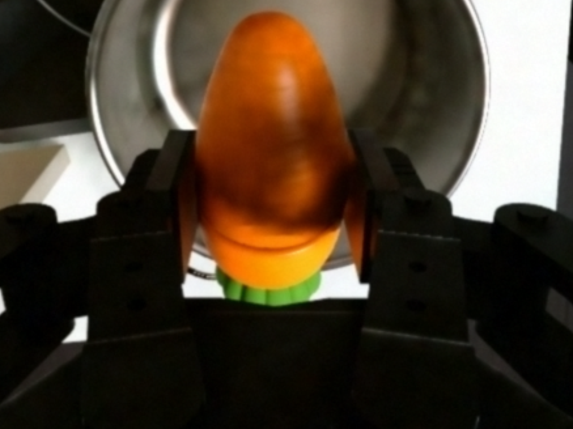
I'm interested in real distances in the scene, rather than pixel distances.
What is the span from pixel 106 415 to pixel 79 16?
0.658 feet

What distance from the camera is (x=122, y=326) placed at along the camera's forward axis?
74 mm

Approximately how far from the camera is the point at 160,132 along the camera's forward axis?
238mm

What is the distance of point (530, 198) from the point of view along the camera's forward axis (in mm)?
266

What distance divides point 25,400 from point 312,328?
0.036 m

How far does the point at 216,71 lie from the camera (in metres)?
0.121

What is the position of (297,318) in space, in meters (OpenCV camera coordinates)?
(0.001, 0.014, 0.086)

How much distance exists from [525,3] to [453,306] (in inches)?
7.13

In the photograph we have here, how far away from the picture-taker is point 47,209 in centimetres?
11.0

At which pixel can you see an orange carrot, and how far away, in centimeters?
[258,179], 12.5 centimeters

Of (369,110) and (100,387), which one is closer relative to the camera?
(100,387)

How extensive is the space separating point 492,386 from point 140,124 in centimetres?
17.5

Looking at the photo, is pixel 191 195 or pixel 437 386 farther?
pixel 191 195

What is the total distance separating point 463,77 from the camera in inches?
7.71

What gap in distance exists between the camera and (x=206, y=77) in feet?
0.776

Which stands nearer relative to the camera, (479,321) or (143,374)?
(143,374)

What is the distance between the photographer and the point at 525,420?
7.1 centimetres

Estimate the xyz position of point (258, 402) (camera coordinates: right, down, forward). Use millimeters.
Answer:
(-3, 21, 72)
